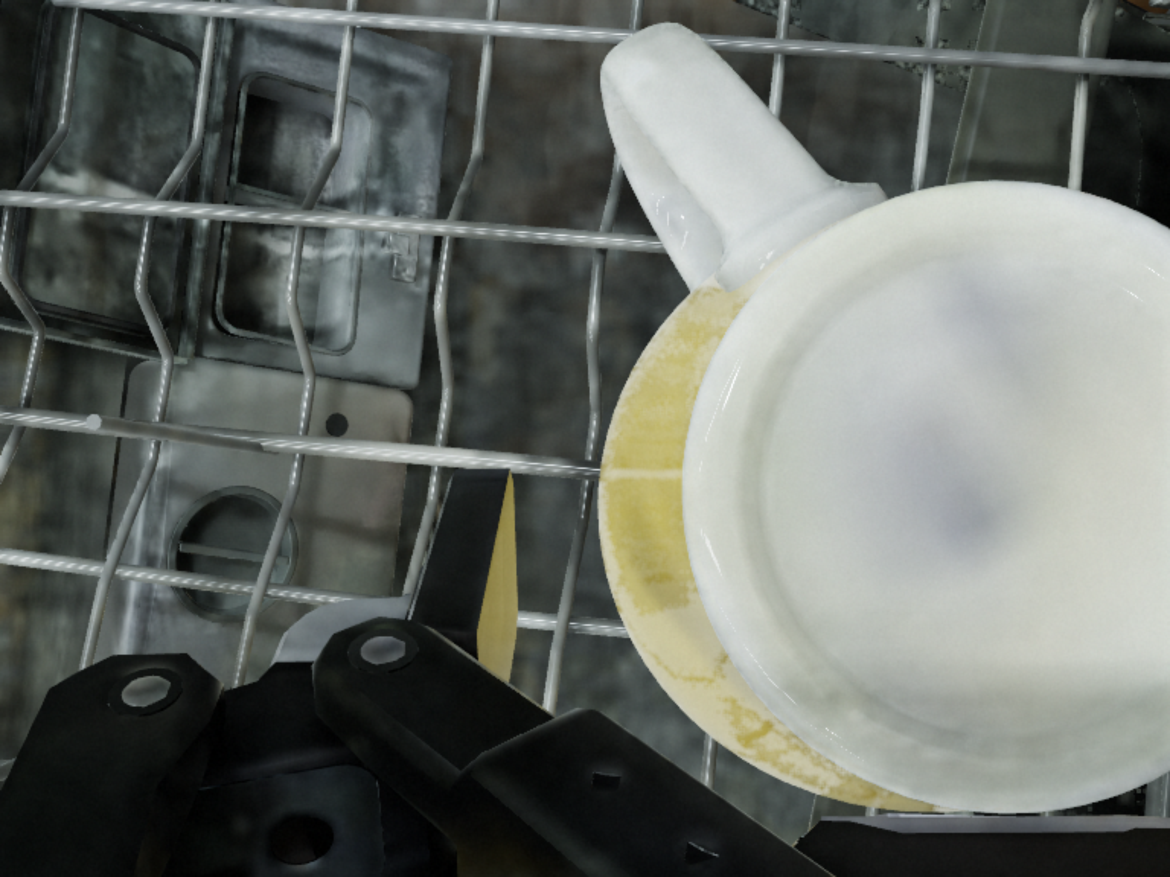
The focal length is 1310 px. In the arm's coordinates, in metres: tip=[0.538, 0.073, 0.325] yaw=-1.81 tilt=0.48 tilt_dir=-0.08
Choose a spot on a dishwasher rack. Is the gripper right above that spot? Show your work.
Dishwasher rack: at (442, 25)
Spot straight below the gripper: (770, 512)
Gap right in the picture: about -0.076 m
Gap up in the picture: about 0.101 m
Picture right, in the arm's axes = (cos(yaw), sin(yaw)) = (cos(-1.81), sin(-1.81)) = (-0.237, -0.972)
Picture up, in the arm's axes = (-sin(yaw), cos(yaw)) = (0.972, -0.237)
Move = gap right * picture right + gap up * picture up = -0.076 * (-0.237, -0.972) + 0.101 * (0.972, -0.237) = (0.116, 0.050) m
Goal = tip + move = (0.538, 0.073) + (0.116, 0.050) = (0.654, 0.123) m
Distance to move = sqrt(0.116^2 + 0.050^2) = 0.126 m
Lined up (within 0.02 m)? 0.126 >= 0.02, so no
